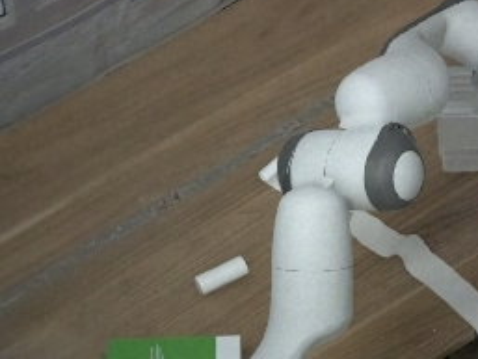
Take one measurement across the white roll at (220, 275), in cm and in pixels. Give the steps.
True span: about 8.3 cm
Edges: (197, 287), (245, 263)
Span in pixels = sqrt((245 - 197)^2 + (287 - 263)^2) = 54 px
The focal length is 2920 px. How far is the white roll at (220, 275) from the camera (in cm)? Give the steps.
Depth = focal length * true span / span in pixels = 2920 * 8.3 / 54 = 448.8 cm
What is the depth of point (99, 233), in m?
4.54
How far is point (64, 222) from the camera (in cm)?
454.9
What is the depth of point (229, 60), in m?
4.73
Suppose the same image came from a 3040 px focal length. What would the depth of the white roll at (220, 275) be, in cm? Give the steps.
Depth = focal length * true span / span in pixels = 3040 * 8.3 / 54 = 467.3 cm
